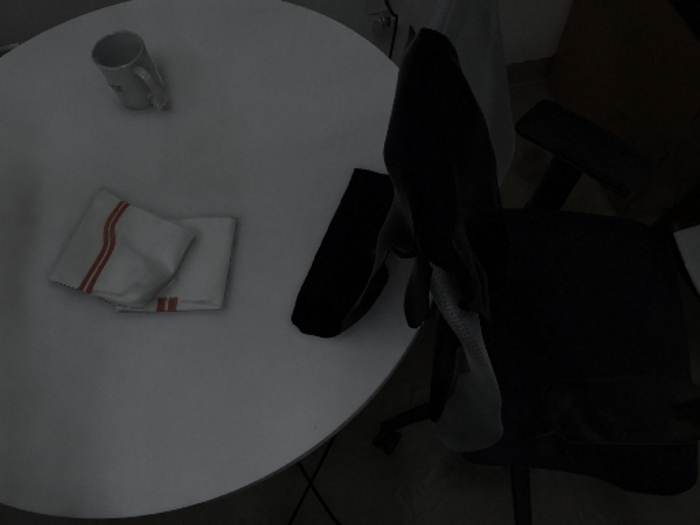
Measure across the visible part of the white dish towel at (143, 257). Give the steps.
Physical size ≈ 14.5 cm
Endpoints: (131, 313), (153, 213)
Size in pixels = √((153 − 131)² + (313 − 213)²) = 102 px
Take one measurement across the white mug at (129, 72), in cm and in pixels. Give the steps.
Physical size ≈ 7.9 cm
Endpoints: (108, 83), (152, 61)
Size in pixels = √((152 − 108)² + (83 − 61)²) = 49 px
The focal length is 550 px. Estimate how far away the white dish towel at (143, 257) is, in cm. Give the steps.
Distance from the camera = focal length × physical size / size in pixels = 550 × 14.5 / 102 = 78.2 cm
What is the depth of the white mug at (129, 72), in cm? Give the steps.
Distance from the camera = focal length × physical size / size in pixels = 550 × 7.9 / 49 = 88.7 cm
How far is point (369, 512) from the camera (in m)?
1.321
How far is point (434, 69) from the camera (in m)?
0.486
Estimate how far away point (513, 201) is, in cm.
166.5
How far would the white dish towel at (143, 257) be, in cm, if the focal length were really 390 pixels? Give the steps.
Distance from the camera = focal length × physical size / size in pixels = 390 × 14.5 / 102 = 55.4 cm
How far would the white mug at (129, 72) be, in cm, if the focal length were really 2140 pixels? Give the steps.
Distance from the camera = focal length × physical size / size in pixels = 2140 × 7.9 / 49 = 345.0 cm
